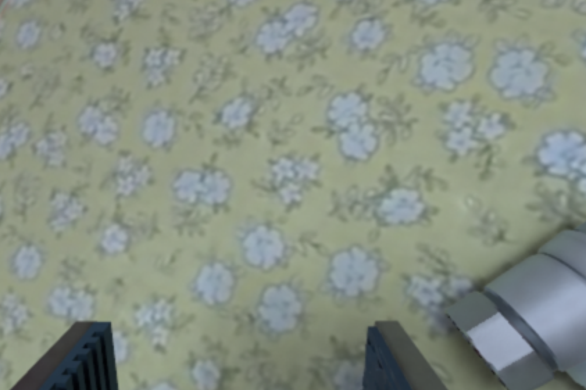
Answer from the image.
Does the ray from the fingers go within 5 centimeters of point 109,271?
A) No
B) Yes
A) No
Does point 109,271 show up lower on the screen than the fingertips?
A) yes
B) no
B) no
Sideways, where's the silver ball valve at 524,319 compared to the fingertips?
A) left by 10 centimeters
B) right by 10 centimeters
B) right by 10 centimeters
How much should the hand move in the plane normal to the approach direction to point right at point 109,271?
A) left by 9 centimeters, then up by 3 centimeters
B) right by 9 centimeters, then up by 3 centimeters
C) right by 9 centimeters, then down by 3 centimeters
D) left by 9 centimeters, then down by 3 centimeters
D) left by 9 centimeters, then down by 3 centimeters
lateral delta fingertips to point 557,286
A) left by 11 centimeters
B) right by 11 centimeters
B) right by 11 centimeters
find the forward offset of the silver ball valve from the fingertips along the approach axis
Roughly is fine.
3 centimeters.
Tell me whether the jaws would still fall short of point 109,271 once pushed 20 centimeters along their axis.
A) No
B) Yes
A) No
